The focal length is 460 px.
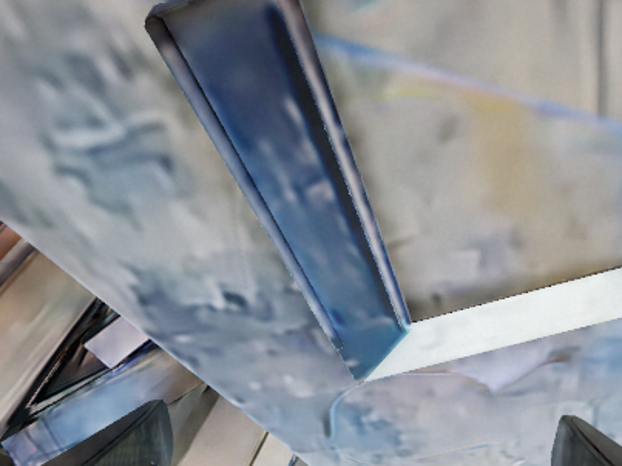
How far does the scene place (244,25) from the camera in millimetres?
79

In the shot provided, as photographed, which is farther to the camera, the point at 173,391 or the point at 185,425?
the point at 173,391

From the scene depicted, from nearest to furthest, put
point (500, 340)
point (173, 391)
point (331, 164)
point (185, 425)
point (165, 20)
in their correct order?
point (165, 20), point (331, 164), point (500, 340), point (185, 425), point (173, 391)

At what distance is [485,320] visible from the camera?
14.3 centimetres

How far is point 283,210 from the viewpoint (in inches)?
4.21

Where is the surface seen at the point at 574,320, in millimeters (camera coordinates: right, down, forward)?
(87, 29, 145)

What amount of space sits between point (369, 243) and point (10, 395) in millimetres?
823

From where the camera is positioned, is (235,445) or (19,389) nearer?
(19,389)

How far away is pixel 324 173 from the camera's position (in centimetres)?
10.0

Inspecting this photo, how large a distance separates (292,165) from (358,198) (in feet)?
0.056

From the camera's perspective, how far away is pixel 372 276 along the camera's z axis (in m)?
0.124

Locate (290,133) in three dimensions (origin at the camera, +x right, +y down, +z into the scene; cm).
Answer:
(-0.4, -2.0, 9.3)

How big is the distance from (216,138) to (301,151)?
1.7cm

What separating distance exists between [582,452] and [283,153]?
7.9 cm

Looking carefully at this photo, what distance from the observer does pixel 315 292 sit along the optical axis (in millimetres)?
127

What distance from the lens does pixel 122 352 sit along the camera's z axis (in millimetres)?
994

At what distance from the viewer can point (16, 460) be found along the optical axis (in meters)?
0.892

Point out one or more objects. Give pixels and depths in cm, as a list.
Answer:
- try square [290, 150]: 9.6 cm
